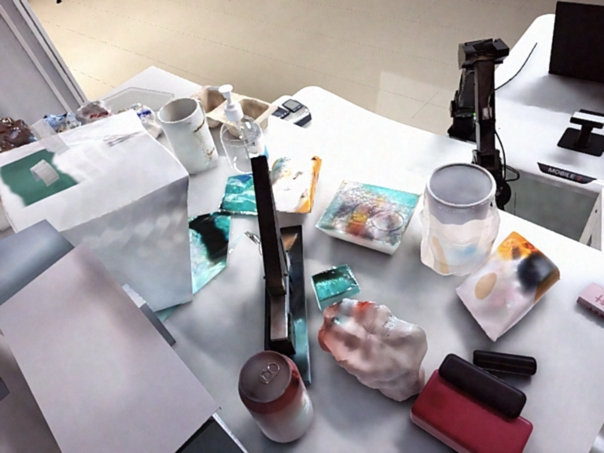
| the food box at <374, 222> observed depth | 0.686 m. |
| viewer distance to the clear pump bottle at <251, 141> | 0.816 m. |
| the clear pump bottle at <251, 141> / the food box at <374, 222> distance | 0.277 m. |
